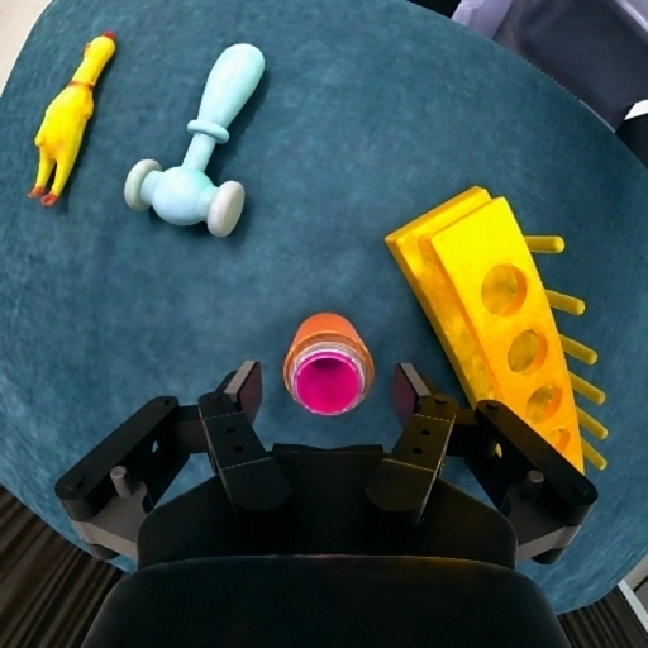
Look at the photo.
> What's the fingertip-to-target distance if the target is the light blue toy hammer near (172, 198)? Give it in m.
0.131 metres
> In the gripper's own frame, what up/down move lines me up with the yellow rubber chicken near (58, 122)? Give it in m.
0.174 metres up
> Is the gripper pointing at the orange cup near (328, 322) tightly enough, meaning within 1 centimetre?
No
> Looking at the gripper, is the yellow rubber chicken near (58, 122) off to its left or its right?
Left
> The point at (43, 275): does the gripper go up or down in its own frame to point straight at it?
Up
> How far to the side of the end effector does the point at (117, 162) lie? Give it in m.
0.156 metres left
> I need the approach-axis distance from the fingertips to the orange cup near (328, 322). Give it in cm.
2.9 centimetres
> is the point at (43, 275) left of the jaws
Yes
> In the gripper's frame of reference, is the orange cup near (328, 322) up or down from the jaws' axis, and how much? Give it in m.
0.022 metres up
